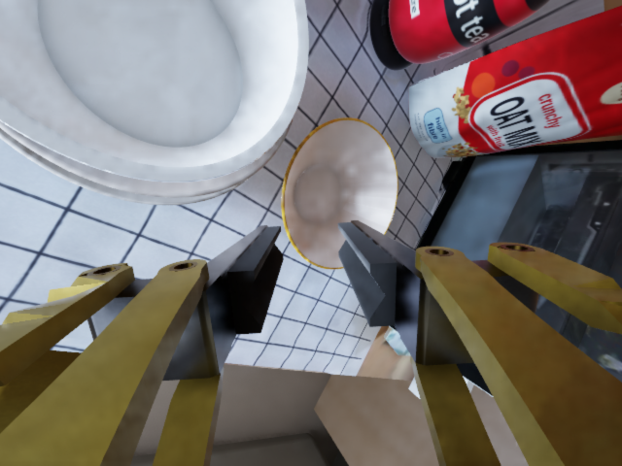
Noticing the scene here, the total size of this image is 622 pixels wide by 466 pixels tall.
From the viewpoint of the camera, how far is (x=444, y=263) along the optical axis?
0.149 ft

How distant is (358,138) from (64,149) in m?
0.222

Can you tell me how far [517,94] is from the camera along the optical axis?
243 mm

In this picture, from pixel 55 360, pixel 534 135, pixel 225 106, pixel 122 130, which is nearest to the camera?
pixel 122 130

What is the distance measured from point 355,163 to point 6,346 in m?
0.279

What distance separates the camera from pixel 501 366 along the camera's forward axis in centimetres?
2.1

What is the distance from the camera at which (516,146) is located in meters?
0.317

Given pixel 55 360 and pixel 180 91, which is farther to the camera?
pixel 55 360

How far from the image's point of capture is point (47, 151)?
0.110m

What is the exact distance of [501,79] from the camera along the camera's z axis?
237 millimetres

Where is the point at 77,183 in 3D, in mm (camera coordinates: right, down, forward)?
(-149, -32, 143)

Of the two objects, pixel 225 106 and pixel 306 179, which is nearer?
pixel 225 106

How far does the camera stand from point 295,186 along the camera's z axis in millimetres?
260

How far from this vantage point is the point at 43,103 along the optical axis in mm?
96

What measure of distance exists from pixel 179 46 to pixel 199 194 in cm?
10.2

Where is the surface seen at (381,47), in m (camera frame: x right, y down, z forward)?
(0.085, -0.226, 0.272)

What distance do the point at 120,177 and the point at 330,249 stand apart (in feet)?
0.651

